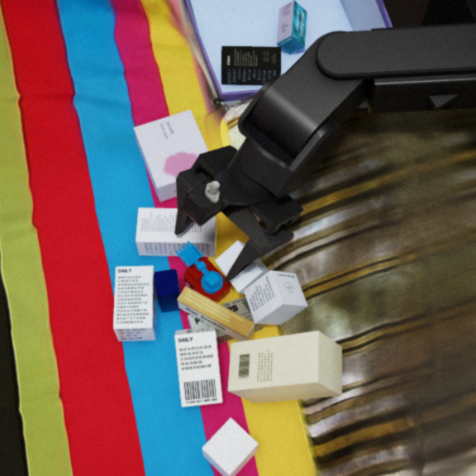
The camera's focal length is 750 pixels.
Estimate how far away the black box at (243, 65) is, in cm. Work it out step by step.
Real span ≈ 8.2 cm
Edge pixels: (221, 65), (280, 65)
Span in pixels = 280 − 221 = 59 px
Distance from the camera = focal length × real span / span in pixels = 750 × 8.2 / 59 = 104.2 cm
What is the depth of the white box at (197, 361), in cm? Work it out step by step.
Real span ≈ 7.5 cm
Edge pixels: (194, 328), (202, 404)
Span in pixels = √((202 − 194)² + (404 − 328)²) = 76 px
Distance from the camera = focal length × real span / span in pixels = 750 × 7.5 / 76 = 74.0 cm
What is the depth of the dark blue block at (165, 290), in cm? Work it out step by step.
Real span ≈ 2.4 cm
Edge pixels: (156, 292), (179, 289)
Span in pixels = √((179 − 156)² + (292 − 289)²) = 23 px
Distance from the camera = focal length × real span / span in pixels = 750 × 2.4 / 23 = 78.3 cm
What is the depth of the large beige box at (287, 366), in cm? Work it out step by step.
Real span ≈ 10.9 cm
Edge pixels: (229, 372), (342, 362)
Span in pixels = √((342 − 229)² + (372 − 362)²) = 113 px
Distance from the camera = focal length × real span / span in pixels = 750 × 10.9 / 113 = 72.3 cm
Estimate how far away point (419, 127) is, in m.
0.795
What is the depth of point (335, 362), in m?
0.715
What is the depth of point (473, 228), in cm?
74.1
